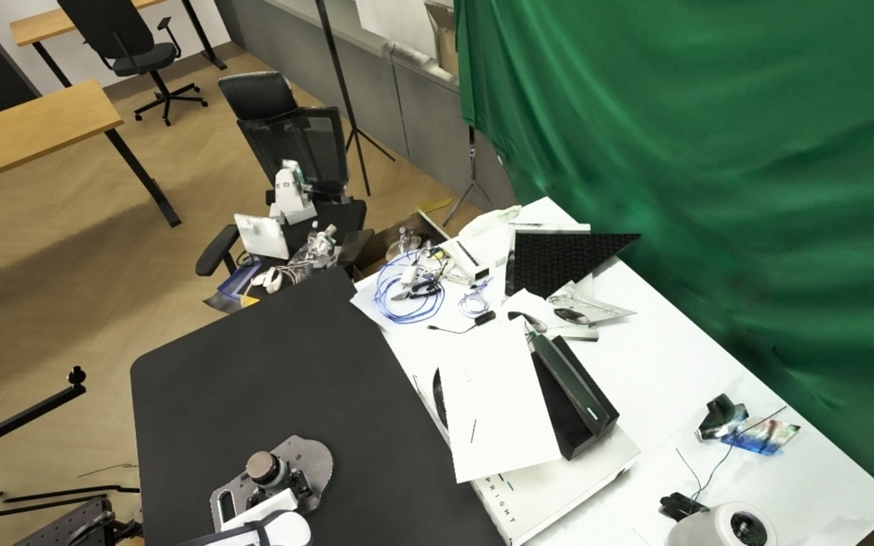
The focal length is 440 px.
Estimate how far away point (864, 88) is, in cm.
75.2
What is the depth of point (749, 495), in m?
0.951
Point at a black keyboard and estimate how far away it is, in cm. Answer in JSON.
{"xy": [544, 267], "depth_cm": 135.3}
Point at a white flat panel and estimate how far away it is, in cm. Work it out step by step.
Pixel: (498, 403)
Opposite edges: (476, 335), (509, 470)
Size in pixels = √((509 - 476)² + (470 - 335)²) = 139 px
True size ≈ 29.7 cm
Depth = focal length · true size / size in pixels = 440 · 29.7 / 139 = 94.0 cm
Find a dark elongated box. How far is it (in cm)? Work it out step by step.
Pixel: (585, 409)
Opposite edges: (537, 336), (603, 428)
Size in pixels = √((603 - 537)² + (428 - 336)²) = 113 px
True size ≈ 22.0 cm
Depth = focal length · true size / size in pixels = 440 · 22.0 / 113 = 85.7 cm
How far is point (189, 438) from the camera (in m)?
1.145
